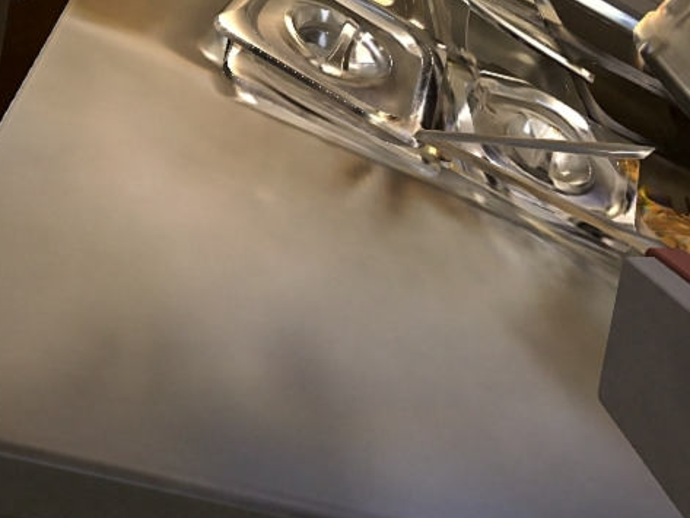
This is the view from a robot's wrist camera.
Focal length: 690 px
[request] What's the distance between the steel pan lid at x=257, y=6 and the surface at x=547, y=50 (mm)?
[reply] ~357 mm
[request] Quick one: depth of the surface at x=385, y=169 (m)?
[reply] ~0.429 m
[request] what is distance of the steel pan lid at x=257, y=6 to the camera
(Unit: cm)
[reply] ~46.4 cm
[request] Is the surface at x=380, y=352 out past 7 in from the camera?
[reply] yep
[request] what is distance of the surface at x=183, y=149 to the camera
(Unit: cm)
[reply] ~34.9 cm
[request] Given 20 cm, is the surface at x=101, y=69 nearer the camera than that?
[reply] nope
